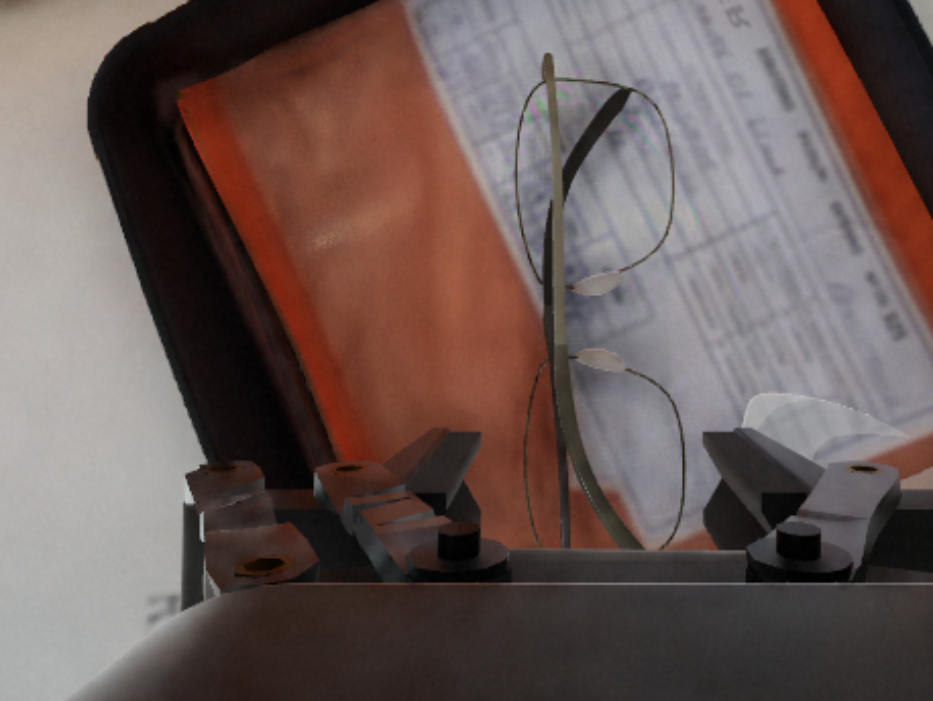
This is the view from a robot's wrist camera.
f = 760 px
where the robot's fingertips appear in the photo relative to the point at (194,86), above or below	below
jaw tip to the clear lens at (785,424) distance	0.053 m
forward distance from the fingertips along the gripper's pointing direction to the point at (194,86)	0.011 m
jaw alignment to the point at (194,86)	left 0.103 m, then up 0.097 m
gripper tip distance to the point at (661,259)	0.059 m
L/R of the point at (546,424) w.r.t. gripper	left
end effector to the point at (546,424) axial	0.019 m
